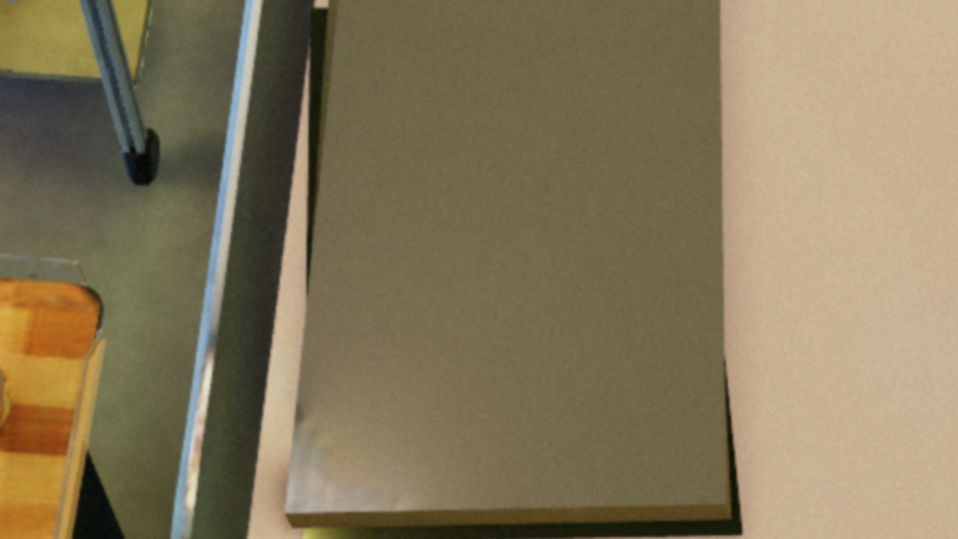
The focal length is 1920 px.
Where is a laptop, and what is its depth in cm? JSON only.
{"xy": [490, 300], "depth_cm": 96.6}
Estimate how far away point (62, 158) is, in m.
1.817
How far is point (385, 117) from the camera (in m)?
1.019
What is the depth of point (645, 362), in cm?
94.9
